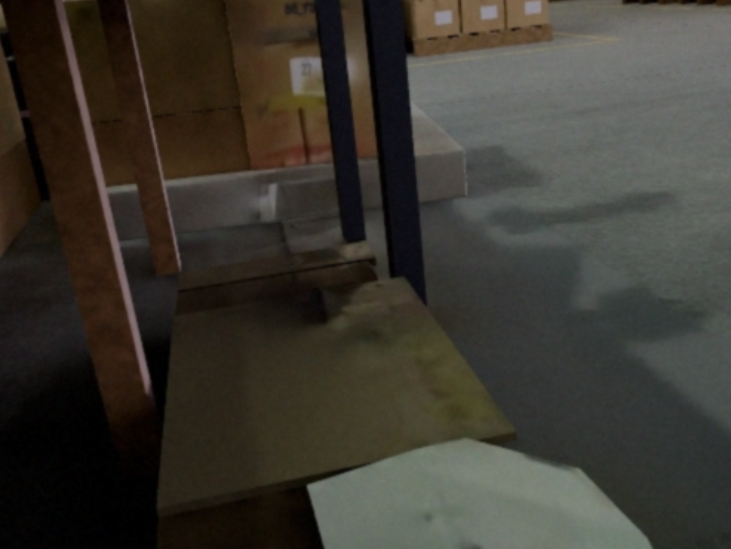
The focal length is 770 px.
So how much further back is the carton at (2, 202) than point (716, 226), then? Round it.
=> approx. 0.5m
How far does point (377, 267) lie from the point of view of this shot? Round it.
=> approx. 1.9m
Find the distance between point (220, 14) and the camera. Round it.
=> approx. 2.2m
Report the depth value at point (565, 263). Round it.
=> approx. 1.8m
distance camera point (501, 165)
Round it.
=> approx. 2.7m
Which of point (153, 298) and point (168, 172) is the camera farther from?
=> point (168, 172)
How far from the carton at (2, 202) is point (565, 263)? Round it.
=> approx. 1.7m
